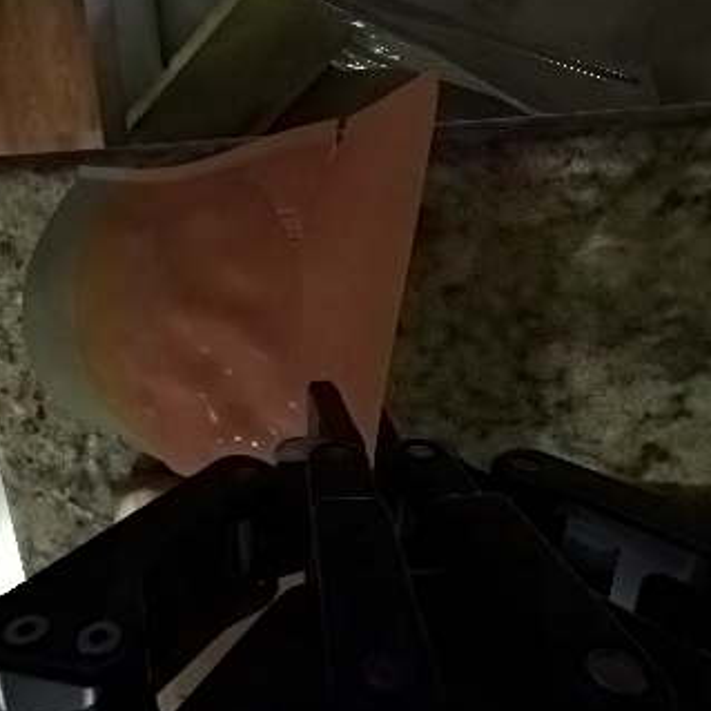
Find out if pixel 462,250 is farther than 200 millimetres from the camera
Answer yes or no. Yes
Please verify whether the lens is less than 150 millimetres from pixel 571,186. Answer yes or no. No
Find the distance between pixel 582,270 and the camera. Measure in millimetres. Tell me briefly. Roughly 272 millimetres.
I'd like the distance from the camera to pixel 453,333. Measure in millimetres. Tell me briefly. Around 287 millimetres.
